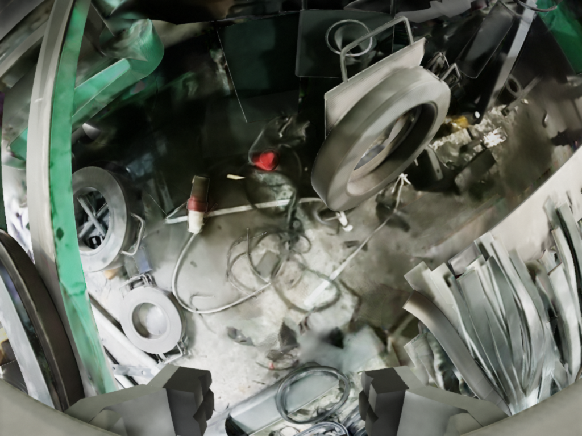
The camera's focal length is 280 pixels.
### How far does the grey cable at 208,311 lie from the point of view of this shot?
Its depth is about 977 mm.

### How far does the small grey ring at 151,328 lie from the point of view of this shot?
Its depth is about 975 mm.

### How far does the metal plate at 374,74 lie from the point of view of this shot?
Its depth is about 509 mm.

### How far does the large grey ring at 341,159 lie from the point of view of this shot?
Its depth is about 598 mm.

